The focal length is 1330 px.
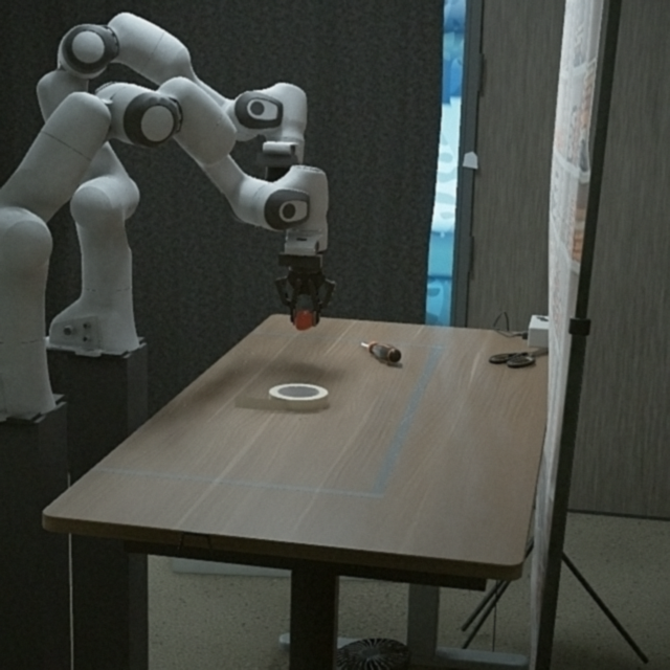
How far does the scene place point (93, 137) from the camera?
2462 millimetres

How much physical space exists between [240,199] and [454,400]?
0.62 m

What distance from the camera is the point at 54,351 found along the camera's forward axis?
9.760 feet

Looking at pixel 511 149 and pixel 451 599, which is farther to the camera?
pixel 511 149

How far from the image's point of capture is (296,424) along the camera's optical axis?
2513mm

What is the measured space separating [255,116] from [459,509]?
4.015 ft

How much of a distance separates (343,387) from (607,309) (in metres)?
1.95

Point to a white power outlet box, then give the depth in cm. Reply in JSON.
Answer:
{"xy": [540, 328], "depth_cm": 314.3}

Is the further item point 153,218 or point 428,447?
point 153,218

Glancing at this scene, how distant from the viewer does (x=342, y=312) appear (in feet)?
15.11

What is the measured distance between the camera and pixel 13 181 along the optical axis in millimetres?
2471

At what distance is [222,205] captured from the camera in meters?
4.58

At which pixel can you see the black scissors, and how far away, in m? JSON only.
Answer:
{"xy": [519, 356], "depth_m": 3.040}

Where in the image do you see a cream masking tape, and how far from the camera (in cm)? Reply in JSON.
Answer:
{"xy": [306, 392], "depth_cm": 268.3}

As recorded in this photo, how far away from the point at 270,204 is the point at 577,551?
2073 mm

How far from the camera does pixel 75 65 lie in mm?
2836

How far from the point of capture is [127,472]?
2225 mm

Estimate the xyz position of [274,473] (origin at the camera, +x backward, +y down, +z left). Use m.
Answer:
(-2.242, 0.234, 0.101)

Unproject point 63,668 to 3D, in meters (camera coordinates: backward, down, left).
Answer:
(-2.706, 0.678, 0.552)

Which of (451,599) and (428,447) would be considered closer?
(428,447)
